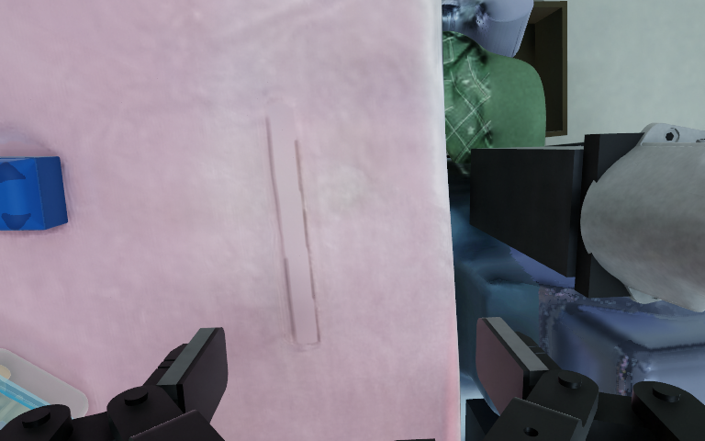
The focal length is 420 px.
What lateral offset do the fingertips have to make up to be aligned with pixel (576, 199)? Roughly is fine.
The left/right gap between the gripper fingers and pixel (576, 199) measures 25 cm to the right.
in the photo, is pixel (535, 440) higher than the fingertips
No.
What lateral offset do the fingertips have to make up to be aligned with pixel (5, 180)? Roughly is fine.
The left/right gap between the gripper fingers and pixel (5, 180) measures 29 cm to the left.
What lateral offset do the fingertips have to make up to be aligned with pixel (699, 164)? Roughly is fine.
The left/right gap between the gripper fingers and pixel (699, 164) measures 29 cm to the right.
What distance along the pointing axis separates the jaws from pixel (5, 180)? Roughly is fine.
Ignoring sideways offset, pixel (5, 180) is ahead of the fingertips along the approach axis by 23 cm.
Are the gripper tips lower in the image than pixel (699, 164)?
Yes.
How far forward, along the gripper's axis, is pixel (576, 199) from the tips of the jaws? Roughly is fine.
In the pointing direction, the distance still to close between the jaws and pixel (576, 199) is 31 cm.
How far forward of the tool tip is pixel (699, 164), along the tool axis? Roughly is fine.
Measured along the approach axis, the fingertips are short of pixel (699, 164) by 20 cm.
